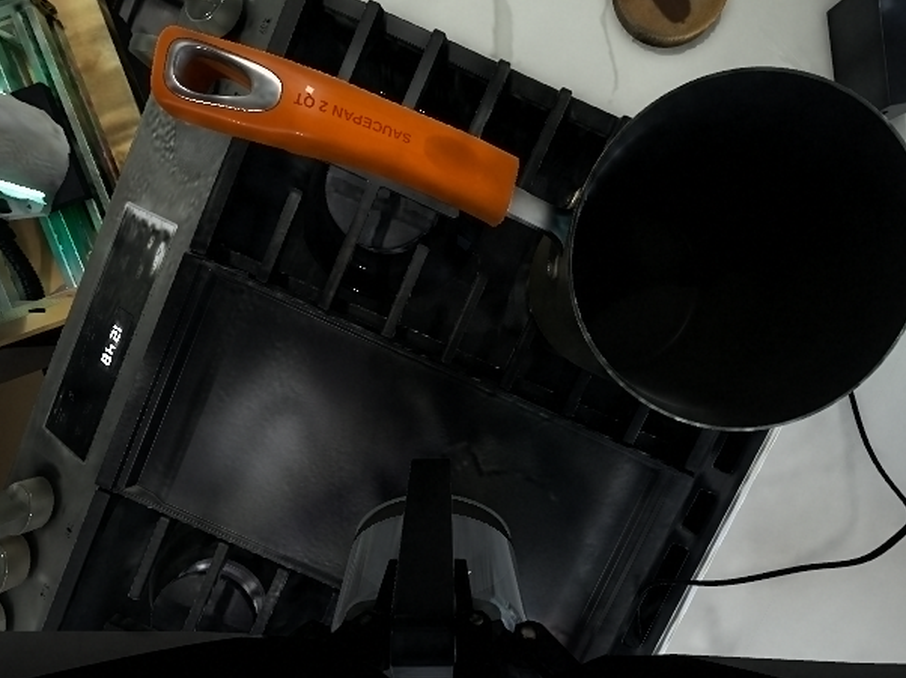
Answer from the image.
Aligning with the stove grate at [229, 172]. Lateral correction? Vertical correction, in inches?
left: 6.9 and up: 11.2
Advance the TCP 1.3 in along its approach direction: would it remain short of the stove grate at [229, 172]?
yes
which direction should the robot hand go, and how much, to face the black pot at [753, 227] straight on
(in inches)
right: 8.7 and up: 8.2
How far should I advance the hand so its fingertips are level with the range knob at [26, 495], in inches? Digits only.
5.1
How far ahead of the fingertips is the thin cable at [891, 543], measured along the gripper's pointing direction, in inches? Digits only.
2.5
